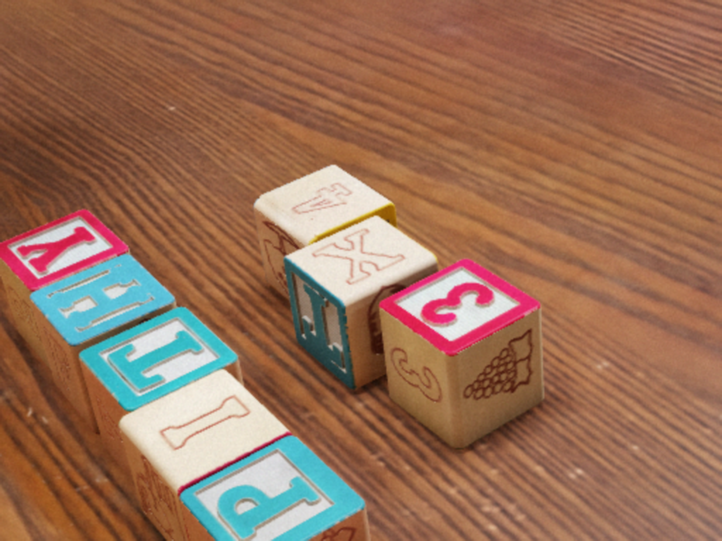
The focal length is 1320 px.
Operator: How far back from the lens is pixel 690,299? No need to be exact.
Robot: Approximately 37 cm.
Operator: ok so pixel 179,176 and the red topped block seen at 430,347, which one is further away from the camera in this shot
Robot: Pixel 179,176 is further.
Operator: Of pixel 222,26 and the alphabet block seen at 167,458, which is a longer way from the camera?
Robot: pixel 222,26
